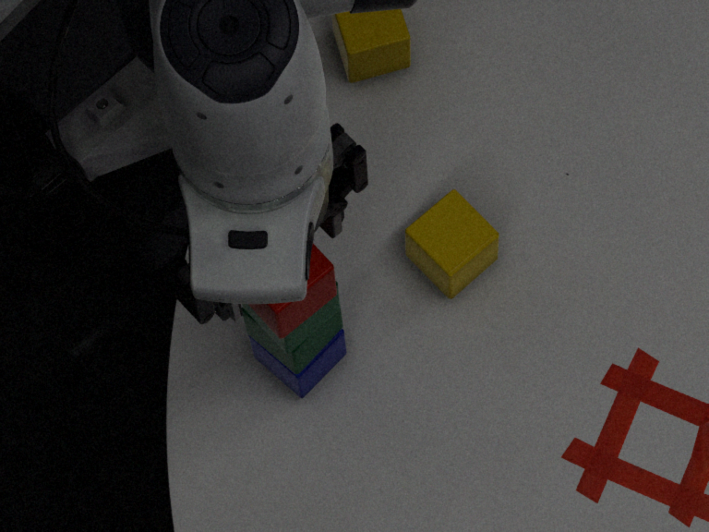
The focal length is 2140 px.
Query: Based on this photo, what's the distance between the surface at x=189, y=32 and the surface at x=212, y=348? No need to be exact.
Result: About 2 feet.
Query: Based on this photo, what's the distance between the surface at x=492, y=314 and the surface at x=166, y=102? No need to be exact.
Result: About 2 feet.
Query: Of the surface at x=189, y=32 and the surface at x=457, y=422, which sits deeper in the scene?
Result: The surface at x=457, y=422.
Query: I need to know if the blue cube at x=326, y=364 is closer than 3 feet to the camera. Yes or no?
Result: No.
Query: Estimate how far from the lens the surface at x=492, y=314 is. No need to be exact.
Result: About 5 feet.
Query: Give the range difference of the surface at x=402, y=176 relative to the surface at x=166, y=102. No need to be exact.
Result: About 2 feet.
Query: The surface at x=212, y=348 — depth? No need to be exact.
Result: About 5 feet.
